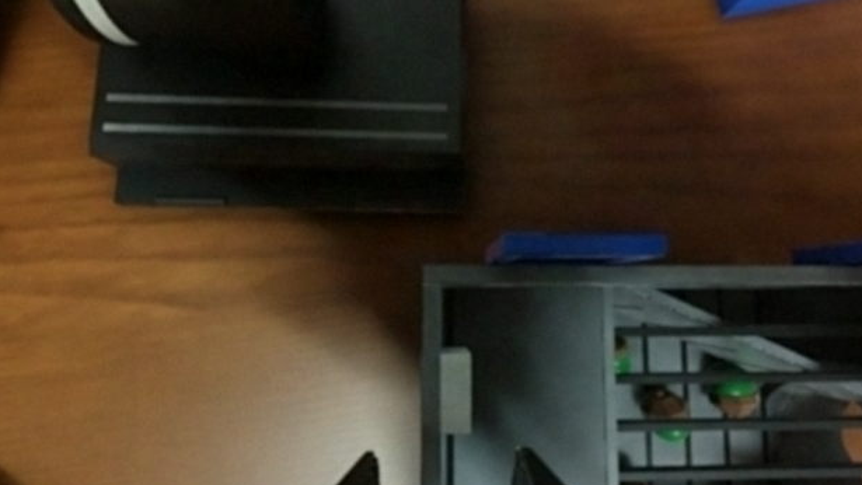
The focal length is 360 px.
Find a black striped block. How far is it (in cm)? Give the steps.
Location: (202, 110)
Edge pixels: (99, 45), (466, 52)
Size in the image = √((466 − 99)² + (52 − 45)²) = 367 px
Actual size ≈ 13.2 cm
Depth = focal length × actual size ÷ size in the image = 360 × 13.2 ÷ 367 = 12.9 cm
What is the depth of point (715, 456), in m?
0.135
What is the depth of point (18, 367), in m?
0.143
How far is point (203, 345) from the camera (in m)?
0.147
